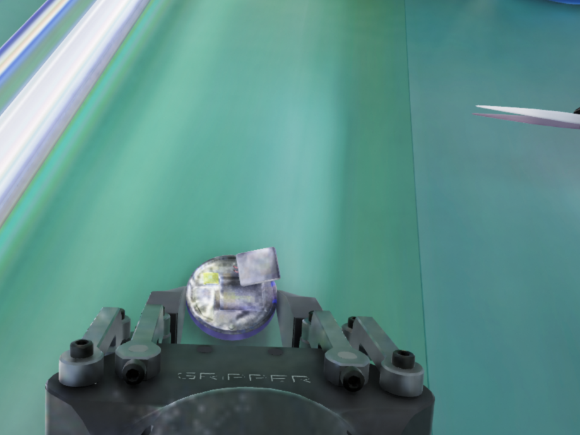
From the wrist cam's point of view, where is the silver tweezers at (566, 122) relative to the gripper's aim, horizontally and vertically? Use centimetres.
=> 19.8 centimetres to the right, 8.4 centimetres up.
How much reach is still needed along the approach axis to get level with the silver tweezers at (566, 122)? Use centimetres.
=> 5.8 centimetres.
